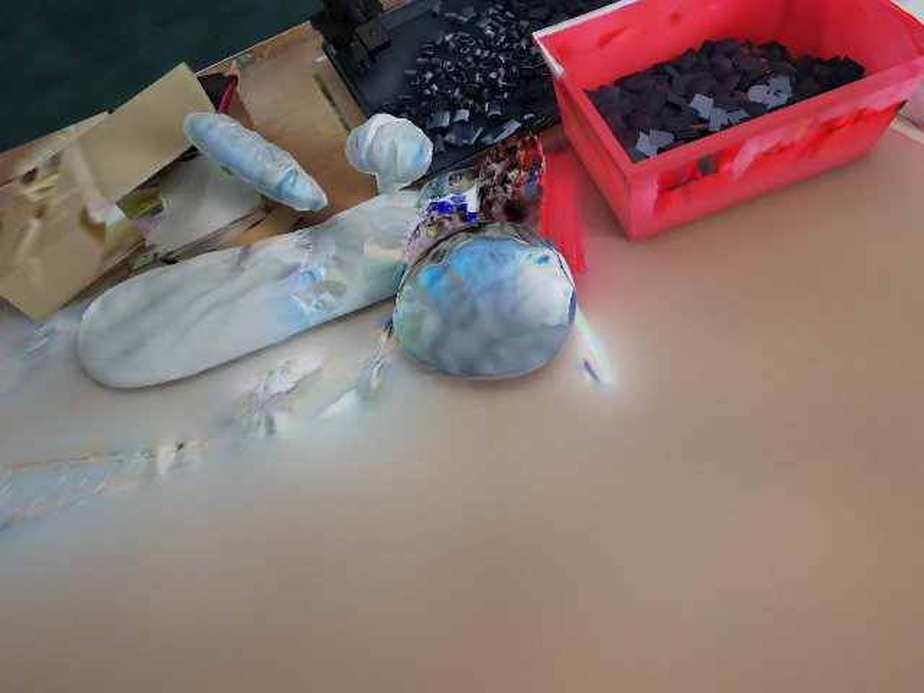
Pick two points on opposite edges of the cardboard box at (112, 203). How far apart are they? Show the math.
Real size ~ 19.1 cm
Edges: (68, 144), (142, 243)
Apparent size = sqrt((142 - 68)**2 + (243 - 144)**2) = 124 px
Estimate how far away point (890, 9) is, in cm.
78.1
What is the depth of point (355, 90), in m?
1.106
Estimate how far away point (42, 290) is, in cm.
95.6
